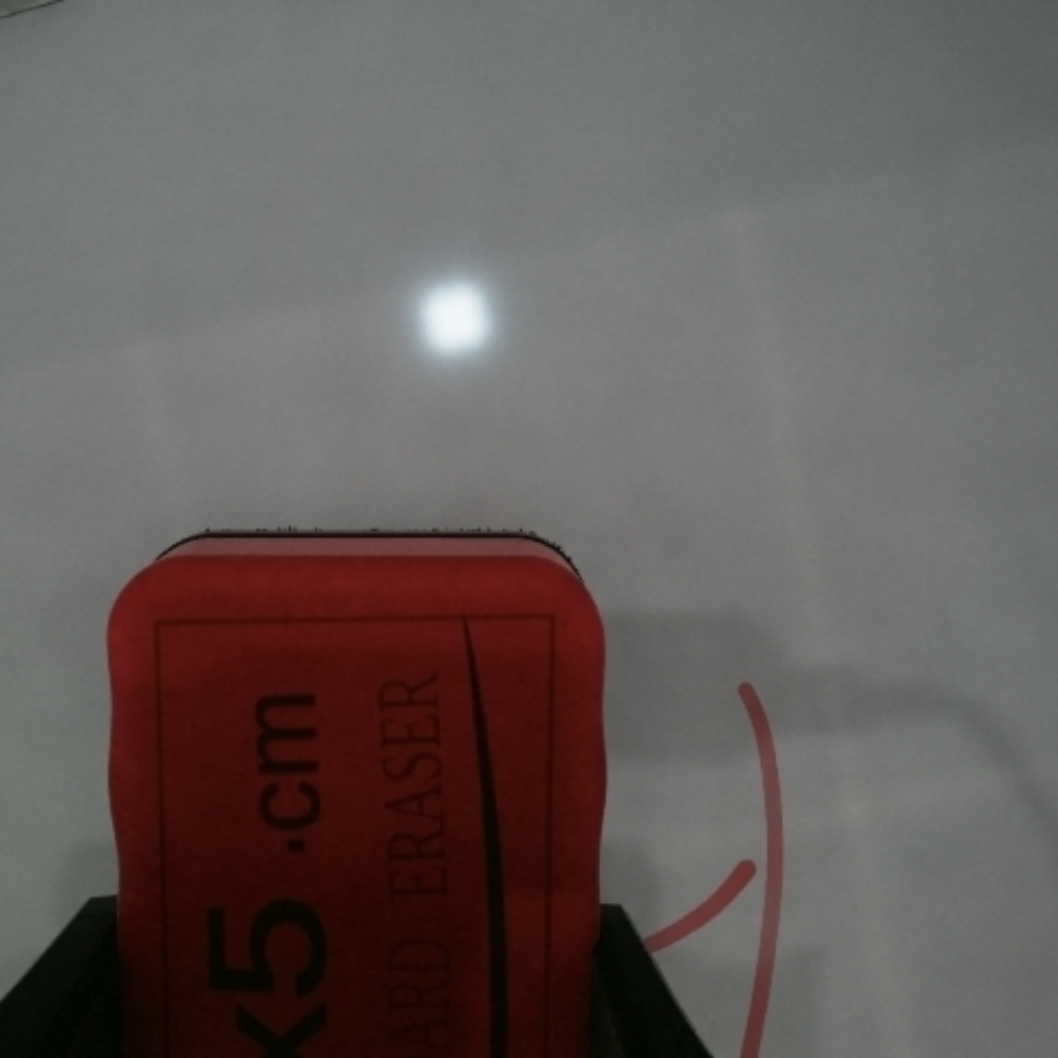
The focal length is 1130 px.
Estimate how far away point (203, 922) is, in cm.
12.8
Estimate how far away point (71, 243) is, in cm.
19.9
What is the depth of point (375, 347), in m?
0.20
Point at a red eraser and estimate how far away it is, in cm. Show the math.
Pixel: (446, 765)
Edge pixels: (108, 792), (605, 792)
Size in the image = 605 - 108 = 497 px
Real size ≈ 5.6 cm
Depth = focal length · real size / size in the image = 1130 · 5.6 / 497 = 12.7 cm
